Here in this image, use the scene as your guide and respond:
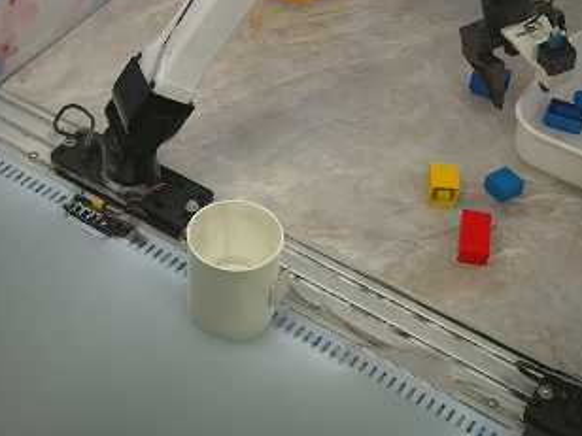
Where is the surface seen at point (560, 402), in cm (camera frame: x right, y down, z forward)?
(26.1, 18.1, 112.5)

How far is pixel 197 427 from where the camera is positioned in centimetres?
109.2

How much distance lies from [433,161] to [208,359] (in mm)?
412

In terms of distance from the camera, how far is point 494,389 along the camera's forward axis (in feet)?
3.786

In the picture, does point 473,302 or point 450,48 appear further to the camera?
point 450,48

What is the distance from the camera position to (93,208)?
1.299m

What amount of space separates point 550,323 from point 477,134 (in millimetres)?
300

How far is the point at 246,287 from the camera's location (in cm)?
110.6

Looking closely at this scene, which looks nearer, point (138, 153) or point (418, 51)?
point (138, 153)

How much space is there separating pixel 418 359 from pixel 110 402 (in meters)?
0.321

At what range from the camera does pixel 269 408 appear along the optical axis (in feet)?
3.658

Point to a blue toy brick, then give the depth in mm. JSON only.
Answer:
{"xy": [569, 116], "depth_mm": 1426}

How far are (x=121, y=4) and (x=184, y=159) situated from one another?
33.3cm

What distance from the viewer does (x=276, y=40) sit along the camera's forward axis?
1.534 m

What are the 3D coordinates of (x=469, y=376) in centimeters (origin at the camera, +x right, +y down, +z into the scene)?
(18.1, 16.2, 116.3)

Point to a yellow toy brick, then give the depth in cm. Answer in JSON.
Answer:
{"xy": [439, 189], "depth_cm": 132.0}

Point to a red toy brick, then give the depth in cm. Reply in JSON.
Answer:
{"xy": [473, 225], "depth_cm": 128.1}

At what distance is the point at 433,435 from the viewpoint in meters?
1.111

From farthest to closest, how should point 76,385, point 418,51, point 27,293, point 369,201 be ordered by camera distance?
point 418,51, point 369,201, point 27,293, point 76,385

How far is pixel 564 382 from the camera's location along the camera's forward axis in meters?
1.104
